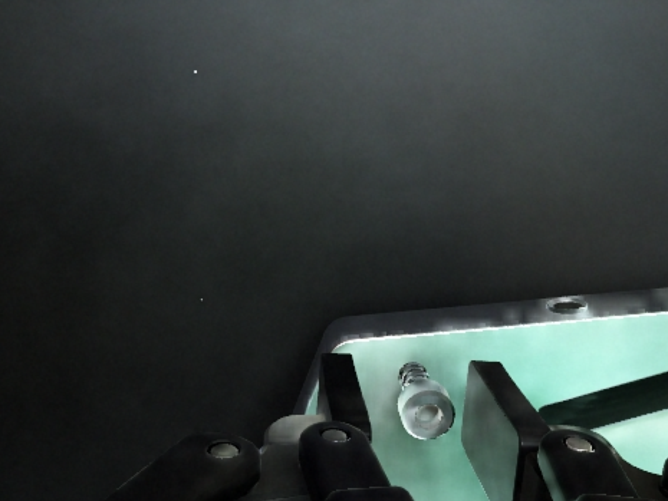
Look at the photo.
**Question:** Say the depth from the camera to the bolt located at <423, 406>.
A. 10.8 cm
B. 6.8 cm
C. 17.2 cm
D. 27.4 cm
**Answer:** C

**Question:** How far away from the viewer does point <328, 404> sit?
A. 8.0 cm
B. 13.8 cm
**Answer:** B

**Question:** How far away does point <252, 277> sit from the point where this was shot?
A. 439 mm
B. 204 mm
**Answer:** B

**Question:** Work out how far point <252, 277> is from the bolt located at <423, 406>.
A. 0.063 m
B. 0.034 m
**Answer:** A

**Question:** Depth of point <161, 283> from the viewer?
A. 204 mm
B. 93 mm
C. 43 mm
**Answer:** A

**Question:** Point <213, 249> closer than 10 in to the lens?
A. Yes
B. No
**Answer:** A

